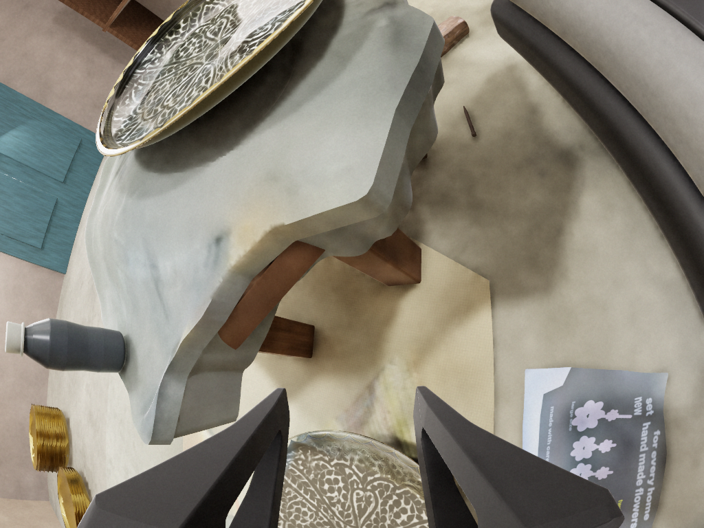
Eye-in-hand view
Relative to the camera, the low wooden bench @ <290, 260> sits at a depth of 22.8cm.
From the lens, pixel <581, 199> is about 29.9cm away.
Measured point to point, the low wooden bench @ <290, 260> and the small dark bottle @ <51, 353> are 21.4cm apart.
